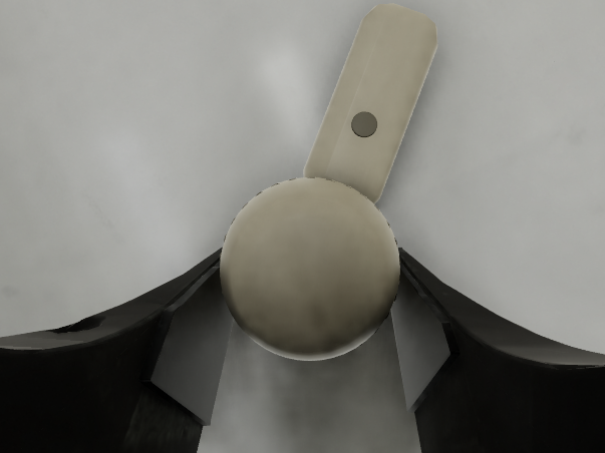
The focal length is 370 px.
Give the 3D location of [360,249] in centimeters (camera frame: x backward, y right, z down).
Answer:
(-10.0, 1.6, 0.6)

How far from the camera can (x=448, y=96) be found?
0.15m

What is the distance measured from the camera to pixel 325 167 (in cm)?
12.8

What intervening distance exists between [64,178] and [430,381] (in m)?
0.16

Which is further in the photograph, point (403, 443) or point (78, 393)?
point (403, 443)

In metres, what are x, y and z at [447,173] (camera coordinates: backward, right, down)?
(-0.154, 0.062, -0.022)

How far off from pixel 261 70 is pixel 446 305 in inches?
4.84

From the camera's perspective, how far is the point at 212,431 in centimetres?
16.1

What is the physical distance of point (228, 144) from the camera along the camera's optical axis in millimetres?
160

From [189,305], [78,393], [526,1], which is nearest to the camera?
[78,393]

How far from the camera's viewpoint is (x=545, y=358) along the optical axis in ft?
0.18

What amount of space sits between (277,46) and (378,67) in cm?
5.5

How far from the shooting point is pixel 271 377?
0.522 feet

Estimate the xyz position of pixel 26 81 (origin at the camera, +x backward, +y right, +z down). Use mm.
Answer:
(-166, -123, -65)

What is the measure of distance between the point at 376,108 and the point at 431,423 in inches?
3.82

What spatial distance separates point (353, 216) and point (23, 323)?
154mm

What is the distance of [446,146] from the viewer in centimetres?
15.4

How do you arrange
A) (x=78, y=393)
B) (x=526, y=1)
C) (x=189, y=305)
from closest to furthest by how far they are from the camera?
(x=78, y=393)
(x=189, y=305)
(x=526, y=1)

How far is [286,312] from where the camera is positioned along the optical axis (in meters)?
0.10

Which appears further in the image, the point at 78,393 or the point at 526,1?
the point at 526,1

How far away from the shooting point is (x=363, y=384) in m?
0.16

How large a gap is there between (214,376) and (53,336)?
0.06 m

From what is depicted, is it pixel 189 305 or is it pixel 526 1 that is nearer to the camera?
pixel 189 305
